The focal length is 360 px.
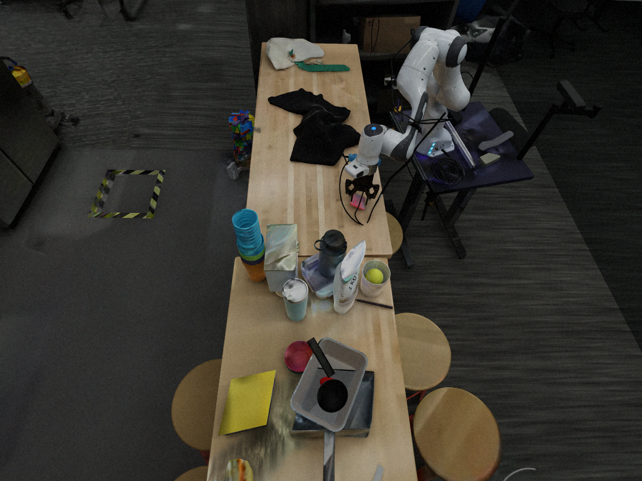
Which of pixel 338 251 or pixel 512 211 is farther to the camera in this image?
pixel 512 211

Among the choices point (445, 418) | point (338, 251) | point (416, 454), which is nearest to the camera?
point (338, 251)

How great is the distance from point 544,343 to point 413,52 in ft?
6.61

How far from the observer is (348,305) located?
1.23m

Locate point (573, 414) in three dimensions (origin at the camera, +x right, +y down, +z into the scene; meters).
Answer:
(1.462, 1.006, 2.071)

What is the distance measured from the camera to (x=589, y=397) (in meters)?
2.13

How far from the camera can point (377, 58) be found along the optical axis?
8.661 feet

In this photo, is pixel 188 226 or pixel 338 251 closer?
pixel 338 251

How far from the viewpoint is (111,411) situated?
77.68 inches

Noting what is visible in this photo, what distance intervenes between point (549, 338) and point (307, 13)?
8.687 feet

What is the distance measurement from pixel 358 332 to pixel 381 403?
23.5 cm

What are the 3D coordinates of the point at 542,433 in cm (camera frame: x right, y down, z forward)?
(124.6, 108.2, 200.8)

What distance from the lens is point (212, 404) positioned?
54.72 inches

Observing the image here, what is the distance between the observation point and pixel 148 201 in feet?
9.18

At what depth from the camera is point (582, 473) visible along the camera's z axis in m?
1.91

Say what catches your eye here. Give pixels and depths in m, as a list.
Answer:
- black cloth [313,142]: 1.694 m
- stool [442,429]: 1.353 m

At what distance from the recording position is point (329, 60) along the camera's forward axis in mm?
2149

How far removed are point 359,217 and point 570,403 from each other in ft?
5.82
